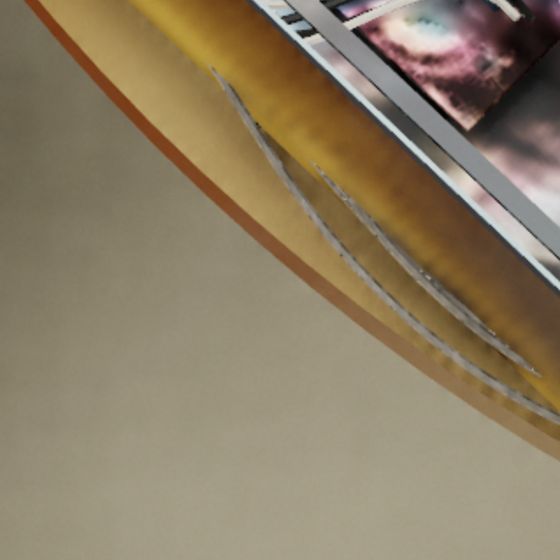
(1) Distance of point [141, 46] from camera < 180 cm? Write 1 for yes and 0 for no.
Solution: 1
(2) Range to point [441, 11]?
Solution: 73.7 cm
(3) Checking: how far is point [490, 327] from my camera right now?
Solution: 71.9 cm
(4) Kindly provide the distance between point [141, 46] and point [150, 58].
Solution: 0.3 cm
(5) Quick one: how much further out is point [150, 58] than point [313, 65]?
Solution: 9.8 cm
